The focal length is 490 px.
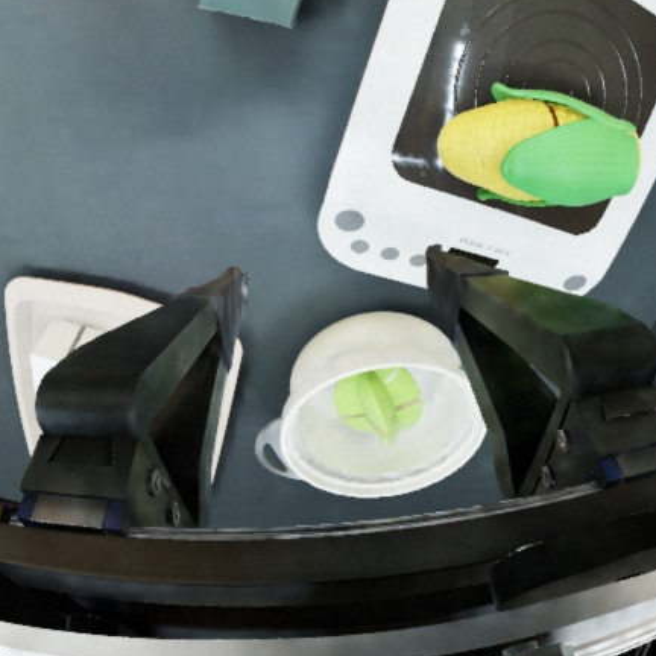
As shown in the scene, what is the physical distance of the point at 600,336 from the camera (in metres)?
0.077

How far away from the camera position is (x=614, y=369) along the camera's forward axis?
0.245ft

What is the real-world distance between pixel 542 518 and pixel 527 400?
56 mm

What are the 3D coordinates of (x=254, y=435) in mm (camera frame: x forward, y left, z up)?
(338, 52, -76)

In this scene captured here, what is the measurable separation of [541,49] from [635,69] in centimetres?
4.9

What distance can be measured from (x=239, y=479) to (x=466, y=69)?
1.066ft

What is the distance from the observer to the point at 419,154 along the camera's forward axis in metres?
0.187

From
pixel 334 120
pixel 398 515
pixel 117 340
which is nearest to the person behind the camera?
pixel 117 340

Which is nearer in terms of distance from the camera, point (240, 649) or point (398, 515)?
point (240, 649)

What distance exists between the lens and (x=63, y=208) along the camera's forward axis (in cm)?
22.8

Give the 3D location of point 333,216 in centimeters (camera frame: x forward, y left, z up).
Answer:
(20.6, -0.2, 4.8)

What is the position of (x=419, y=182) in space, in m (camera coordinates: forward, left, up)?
(0.195, -0.038, 0.060)

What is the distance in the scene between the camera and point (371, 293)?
26.9 cm

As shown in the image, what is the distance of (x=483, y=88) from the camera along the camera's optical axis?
17.0cm

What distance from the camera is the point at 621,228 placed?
211 mm

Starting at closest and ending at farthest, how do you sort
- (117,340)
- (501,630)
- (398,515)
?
(501,630) → (117,340) → (398,515)

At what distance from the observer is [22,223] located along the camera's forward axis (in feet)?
0.758

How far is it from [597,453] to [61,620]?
0.100 m

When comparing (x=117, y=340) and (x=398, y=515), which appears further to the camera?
(x=398, y=515)

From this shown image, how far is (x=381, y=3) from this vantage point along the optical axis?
0.176 metres

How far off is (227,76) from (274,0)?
5.5 centimetres

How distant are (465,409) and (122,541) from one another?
0.241 metres
